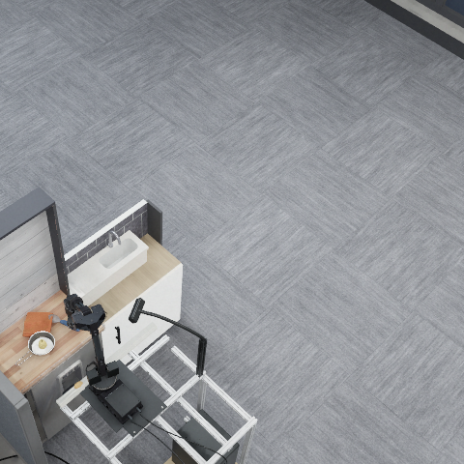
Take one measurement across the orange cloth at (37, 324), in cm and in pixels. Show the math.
Real size ≈ 9.8 cm
Opposite edges: (24, 324), (51, 324)
Apparent size = 51 - 24 = 27 px
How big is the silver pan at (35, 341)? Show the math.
Real size ≈ 9.6 cm
Opposite edges: (28, 344), (55, 344)
Apparent size = 55 - 28 = 27 px
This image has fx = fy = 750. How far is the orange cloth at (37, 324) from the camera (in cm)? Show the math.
Depth = focal length · real size / apparent size = 750 · 9.8 / 27 = 272.2 cm
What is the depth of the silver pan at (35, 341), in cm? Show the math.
Depth = focal length · real size / apparent size = 750 · 9.6 / 27 = 266.7 cm
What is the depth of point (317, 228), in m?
3.940
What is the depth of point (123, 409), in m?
2.581
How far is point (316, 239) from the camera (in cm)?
389.7
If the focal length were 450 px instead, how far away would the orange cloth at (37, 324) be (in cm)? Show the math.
Depth = focal length · real size / apparent size = 450 · 9.8 / 27 = 163.3 cm
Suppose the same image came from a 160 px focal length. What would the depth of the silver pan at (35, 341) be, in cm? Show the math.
Depth = focal length · real size / apparent size = 160 · 9.6 / 27 = 56.9 cm
